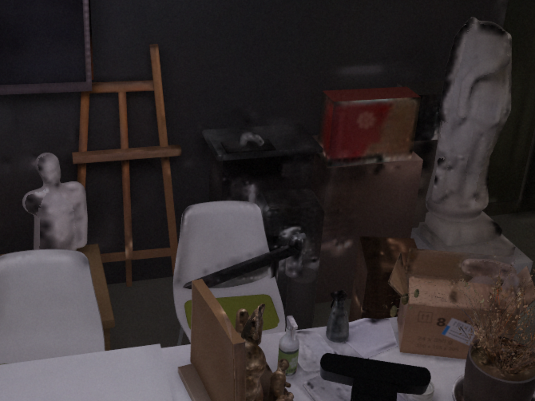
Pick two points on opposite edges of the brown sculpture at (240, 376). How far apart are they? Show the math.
True span ≈ 33.5 cm
Edge pixels: (190, 398), (284, 358)
Apparent span = √((284 - 190)² + (398 - 358)²) = 102 px
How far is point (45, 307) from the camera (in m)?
3.016
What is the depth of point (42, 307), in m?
3.014
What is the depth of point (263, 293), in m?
3.418
